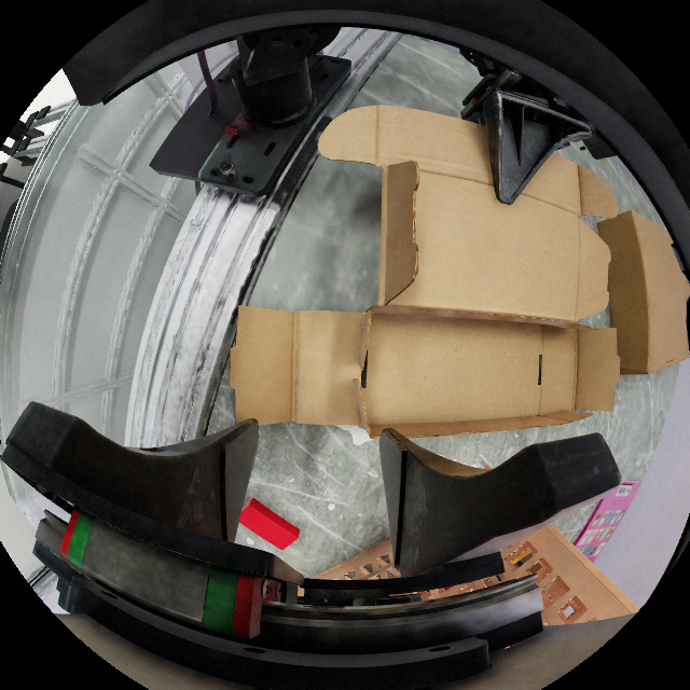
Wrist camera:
1. What distance is pixel (288,373) from the camera at, in cm? Use a full sentence.
By my estimate, pixel (288,373) is 20.8 cm from the camera.
2. the depth at the small red block at (279,537), in cm? Use a full sentence.
The small red block at (279,537) has a depth from the camera of 21.4 cm.
3. Of the open brown cardboard box at (528,243) and pixel (422,460), which has the smaller depth? Use a full sentence.
Weighing the open brown cardboard box at (528,243) against pixel (422,460) for camera distance, the nearer is pixel (422,460).
4. If you measured straight from pixel (288,373) to pixel (207,170) with a ruler, what would you get, in cm? Tell me briefly.
Straight-line distance, pixel (288,373) to pixel (207,170): 19.2 cm.
5. Which sits further from the lens, pixel (464,195) or pixel (408,466)? Use a full sentence.
As for pixel (408,466) and pixel (464,195), the farther away is pixel (464,195).
6. How far away from the viewer does pixel (190,289) sit, in cm? Use a full sentence.
In this image, the depth of pixel (190,289) is roughly 21.5 cm.
